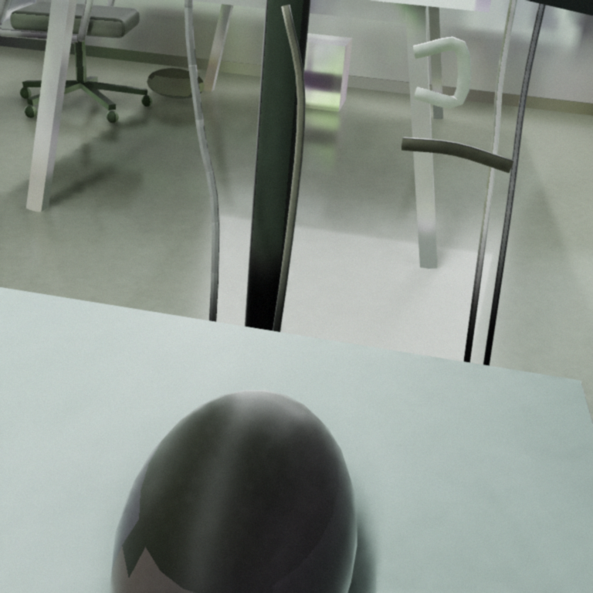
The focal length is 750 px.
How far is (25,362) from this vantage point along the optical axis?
279mm

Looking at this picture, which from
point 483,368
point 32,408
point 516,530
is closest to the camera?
point 516,530

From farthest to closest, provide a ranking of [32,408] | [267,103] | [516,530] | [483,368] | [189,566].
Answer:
1. [267,103]
2. [483,368]
3. [32,408]
4. [516,530]
5. [189,566]

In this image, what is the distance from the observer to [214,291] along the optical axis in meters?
0.560

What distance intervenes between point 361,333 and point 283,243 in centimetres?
121.0

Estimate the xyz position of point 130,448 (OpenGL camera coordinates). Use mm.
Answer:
(-53, -48, -240)

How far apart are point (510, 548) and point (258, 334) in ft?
0.442

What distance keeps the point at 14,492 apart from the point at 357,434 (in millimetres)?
109

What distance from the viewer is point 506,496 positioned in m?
0.234

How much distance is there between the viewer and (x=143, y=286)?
6.489 feet

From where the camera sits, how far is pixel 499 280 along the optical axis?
27.95 inches

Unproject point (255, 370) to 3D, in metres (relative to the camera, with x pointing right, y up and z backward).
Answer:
(-0.016, -0.028, -0.286)

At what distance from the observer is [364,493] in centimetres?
23.0

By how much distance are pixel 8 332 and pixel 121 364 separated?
51mm

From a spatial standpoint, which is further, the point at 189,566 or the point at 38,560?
the point at 38,560

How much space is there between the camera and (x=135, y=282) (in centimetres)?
199.0

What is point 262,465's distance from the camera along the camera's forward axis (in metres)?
0.180

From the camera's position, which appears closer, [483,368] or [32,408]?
[32,408]

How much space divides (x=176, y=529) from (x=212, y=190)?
0.402m

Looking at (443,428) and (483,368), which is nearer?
(443,428)

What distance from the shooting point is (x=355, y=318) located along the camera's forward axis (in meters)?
1.911

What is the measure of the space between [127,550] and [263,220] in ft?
1.577

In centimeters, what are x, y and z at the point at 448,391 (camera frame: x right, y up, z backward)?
(5.7, -3.6, -28.4)
